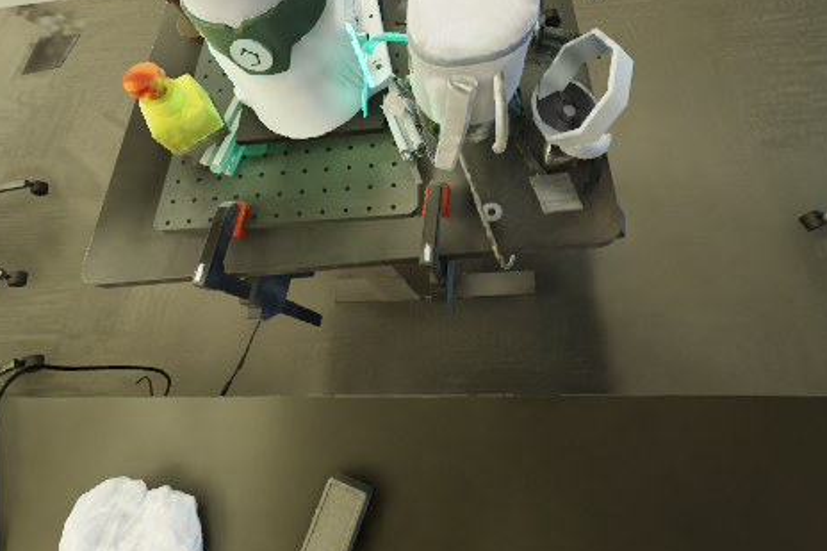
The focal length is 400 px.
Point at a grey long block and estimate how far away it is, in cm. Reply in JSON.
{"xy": [341, 496], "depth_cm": 45.7}
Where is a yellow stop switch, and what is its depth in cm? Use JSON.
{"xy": [188, 111], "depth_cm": 41.4}
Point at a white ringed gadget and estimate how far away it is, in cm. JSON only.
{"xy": [578, 138], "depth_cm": 31.2}
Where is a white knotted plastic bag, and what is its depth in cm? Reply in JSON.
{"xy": [125, 525], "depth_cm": 45.8}
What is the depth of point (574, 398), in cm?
49.0
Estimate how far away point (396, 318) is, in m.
1.286
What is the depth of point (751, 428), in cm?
45.5
